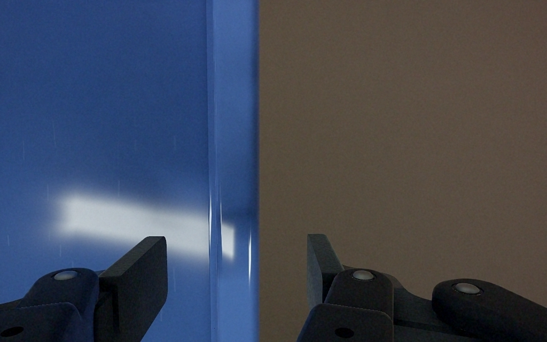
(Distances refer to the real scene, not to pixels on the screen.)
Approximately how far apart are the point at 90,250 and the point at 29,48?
9.5 cm

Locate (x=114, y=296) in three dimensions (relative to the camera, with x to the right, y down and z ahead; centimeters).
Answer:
(-3.6, 2.8, 8.3)

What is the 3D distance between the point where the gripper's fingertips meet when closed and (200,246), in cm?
3.5

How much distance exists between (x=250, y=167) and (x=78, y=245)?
10.4cm

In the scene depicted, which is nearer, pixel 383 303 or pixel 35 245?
pixel 383 303

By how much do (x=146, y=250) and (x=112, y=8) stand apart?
107 millimetres

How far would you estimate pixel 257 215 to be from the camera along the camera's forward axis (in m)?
0.123

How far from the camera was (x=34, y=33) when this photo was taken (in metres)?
0.164

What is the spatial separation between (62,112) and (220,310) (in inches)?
4.42

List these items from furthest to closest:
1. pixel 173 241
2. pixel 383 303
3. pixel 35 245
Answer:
pixel 35 245 → pixel 173 241 → pixel 383 303

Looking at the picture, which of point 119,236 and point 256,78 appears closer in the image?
point 256,78

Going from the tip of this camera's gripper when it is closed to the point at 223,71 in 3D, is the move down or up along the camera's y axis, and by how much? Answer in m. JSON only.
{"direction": "up", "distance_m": 0.062}

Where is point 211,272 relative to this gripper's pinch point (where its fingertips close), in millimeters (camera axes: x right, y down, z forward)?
(-14, 12, 31)

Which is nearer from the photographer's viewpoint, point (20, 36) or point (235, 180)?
point (235, 180)

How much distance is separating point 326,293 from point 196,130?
0.090 m

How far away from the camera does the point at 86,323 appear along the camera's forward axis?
2.48 inches

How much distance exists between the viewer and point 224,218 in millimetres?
123

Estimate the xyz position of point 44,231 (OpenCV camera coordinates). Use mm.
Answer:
(-108, 29, 175)

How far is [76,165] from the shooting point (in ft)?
0.544

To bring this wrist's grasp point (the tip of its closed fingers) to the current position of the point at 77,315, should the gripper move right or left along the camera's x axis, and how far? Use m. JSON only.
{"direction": "left", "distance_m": 0.018}

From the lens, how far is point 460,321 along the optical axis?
0.209ft

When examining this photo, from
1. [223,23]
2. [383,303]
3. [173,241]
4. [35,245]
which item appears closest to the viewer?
[383,303]

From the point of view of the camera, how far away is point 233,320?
0.126 metres

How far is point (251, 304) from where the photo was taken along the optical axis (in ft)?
0.408

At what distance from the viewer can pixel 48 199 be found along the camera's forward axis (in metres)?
0.172

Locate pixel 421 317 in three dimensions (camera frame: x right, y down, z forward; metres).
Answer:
(0.028, 0.028, 0.070)

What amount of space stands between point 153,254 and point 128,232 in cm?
6.2
